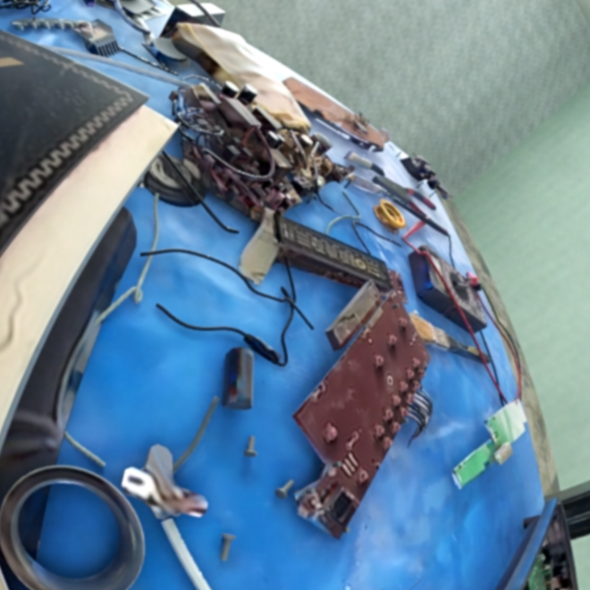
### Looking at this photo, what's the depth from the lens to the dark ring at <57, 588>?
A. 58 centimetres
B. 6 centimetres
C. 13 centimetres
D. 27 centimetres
B

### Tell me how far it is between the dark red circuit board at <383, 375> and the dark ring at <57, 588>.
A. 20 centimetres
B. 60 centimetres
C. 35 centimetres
A

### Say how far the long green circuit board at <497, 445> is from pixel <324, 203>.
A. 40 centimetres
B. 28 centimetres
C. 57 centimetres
B

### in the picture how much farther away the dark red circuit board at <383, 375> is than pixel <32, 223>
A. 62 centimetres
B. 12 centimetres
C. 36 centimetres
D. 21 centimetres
B

